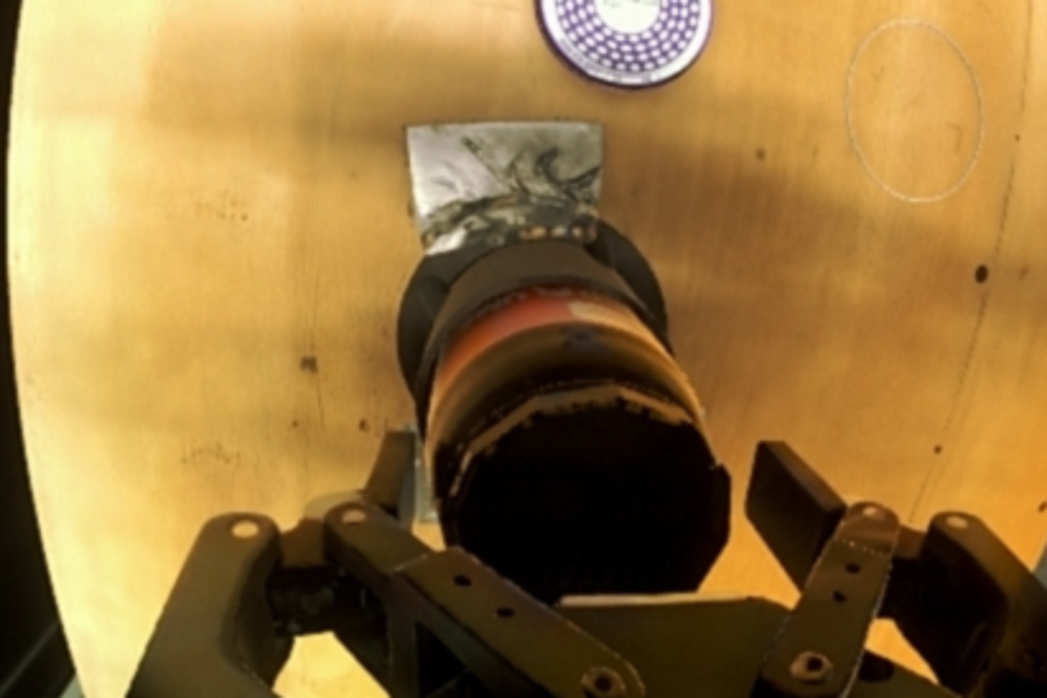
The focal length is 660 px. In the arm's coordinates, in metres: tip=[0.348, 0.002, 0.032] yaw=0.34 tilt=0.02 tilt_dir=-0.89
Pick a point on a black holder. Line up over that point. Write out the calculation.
Black holder: at (436, 301)
Spot straight below the gripper: (548, 351)
Gap right in the picture: about -0.042 m
Gap up in the picture: about 0.022 m
Picture right, in the arm's axes = (cos(yaw), sin(yaw)) = (cos(0.34), sin(0.34)) = (0.943, 0.333)
Picture up, in the arm's axes = (-sin(yaw), cos(yaw)) = (-0.333, 0.943)
Move = gap right * picture right + gap up * picture up = -0.042 * (0.943, 0.333) + 0.022 * (-0.333, 0.943) = (-0.047, 0.007) m
New position = tip + move = (0.348, 0.002) + (-0.047, 0.007) = (0.301, 0.009) m
Distance to move = sqrt((-0.047)^2 + 0.007^2) = 0.048 m
Lined up before moving (within 0.02 m)? 0.048 >= 0.02, so no
